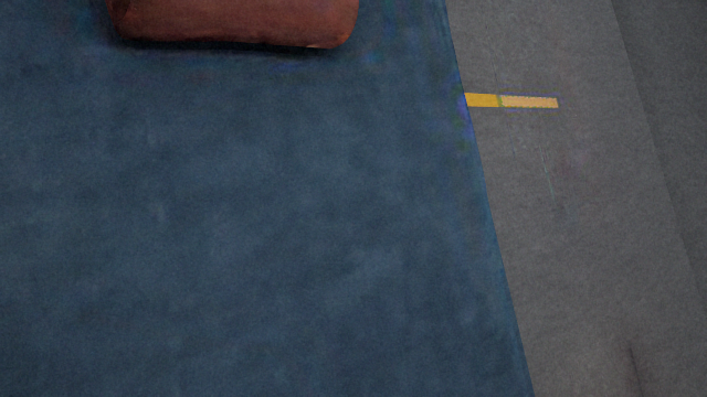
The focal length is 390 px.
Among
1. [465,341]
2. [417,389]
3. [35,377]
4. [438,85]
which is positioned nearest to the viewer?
[35,377]

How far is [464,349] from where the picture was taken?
213mm

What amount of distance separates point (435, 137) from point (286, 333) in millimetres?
138

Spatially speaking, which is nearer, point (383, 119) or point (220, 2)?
point (220, 2)

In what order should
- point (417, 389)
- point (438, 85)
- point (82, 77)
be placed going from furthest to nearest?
point (438, 85) > point (417, 389) > point (82, 77)

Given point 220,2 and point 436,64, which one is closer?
point 220,2

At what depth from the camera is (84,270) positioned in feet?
0.46

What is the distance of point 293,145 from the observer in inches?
7.40

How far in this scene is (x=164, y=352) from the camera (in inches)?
5.75

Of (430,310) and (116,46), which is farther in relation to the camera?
(430,310)

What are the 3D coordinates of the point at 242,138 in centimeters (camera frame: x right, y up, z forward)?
(-5.0, 2.7, 17.7)

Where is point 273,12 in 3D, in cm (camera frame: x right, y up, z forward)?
(-3.5, 8.2, 17.3)

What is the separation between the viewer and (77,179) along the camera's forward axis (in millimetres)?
144

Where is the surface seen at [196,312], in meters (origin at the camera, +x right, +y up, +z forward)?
(-0.061, -0.045, 0.154)

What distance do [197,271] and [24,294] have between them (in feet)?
0.18

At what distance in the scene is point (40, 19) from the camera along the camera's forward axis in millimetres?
148

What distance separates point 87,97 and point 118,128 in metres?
0.01

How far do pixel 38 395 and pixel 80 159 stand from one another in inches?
3.15

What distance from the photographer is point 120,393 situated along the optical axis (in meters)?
0.14

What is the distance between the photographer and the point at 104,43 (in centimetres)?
15.7

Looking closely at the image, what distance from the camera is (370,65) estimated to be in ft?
0.72

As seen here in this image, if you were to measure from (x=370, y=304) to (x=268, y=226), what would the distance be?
62 mm

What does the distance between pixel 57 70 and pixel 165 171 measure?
0.171 ft
